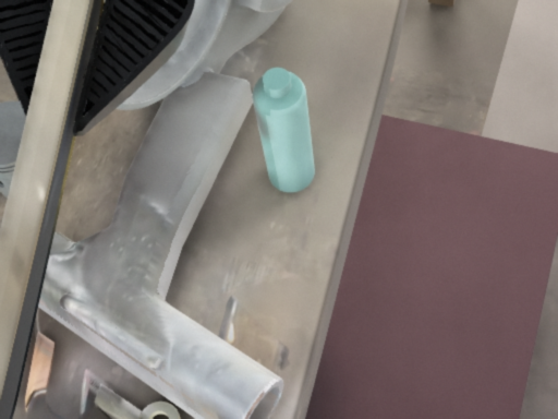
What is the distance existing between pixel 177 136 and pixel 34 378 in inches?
7.83

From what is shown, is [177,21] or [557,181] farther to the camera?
[557,181]

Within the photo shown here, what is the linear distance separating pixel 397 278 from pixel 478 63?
0.585 m

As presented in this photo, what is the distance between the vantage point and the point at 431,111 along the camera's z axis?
1.455 meters

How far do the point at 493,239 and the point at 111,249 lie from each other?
68.1 centimetres

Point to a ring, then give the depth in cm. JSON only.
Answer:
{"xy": [169, 411], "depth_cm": 54.0}

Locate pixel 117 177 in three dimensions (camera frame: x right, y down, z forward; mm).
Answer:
(-129, -26, 645)

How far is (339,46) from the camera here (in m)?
0.688

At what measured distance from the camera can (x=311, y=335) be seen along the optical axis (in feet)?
1.852

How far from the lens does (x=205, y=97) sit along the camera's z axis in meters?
0.616

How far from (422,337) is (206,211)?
0.513m

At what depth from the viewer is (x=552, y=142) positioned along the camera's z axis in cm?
139.9

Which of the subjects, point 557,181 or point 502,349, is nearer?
point 502,349

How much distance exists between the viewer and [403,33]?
154.9 cm

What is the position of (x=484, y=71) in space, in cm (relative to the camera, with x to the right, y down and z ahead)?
(37.7, -25.3, 148.6)

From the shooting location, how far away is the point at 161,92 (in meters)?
0.579

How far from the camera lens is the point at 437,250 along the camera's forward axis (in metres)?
1.102

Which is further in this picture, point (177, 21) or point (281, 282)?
point (281, 282)

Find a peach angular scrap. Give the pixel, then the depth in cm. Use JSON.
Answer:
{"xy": [44, 356], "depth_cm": 57.4}
